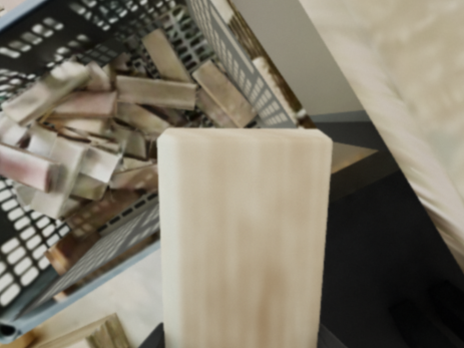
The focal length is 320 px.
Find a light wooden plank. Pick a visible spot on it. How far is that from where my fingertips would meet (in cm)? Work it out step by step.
Where the fingertips would meet: pixel (239, 338), depth ≈ 10.7 cm
Light wooden plank: pixel (228, 308), depth ≈ 9.6 cm
Forward = object depth - fingertip depth = 9.6 - 10.7 = -1.1 cm
Right of the fingertips ≈ -0.4 cm
Down from the fingertips ≈ -1.7 cm
Straight-line distance = √(forward² + right² + down²) = √((-1.1)² + (-0.4)² + (-1.7)²) = 2.1 cm
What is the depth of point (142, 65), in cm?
64.5
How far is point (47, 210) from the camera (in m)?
0.525
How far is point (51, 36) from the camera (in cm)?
46.0
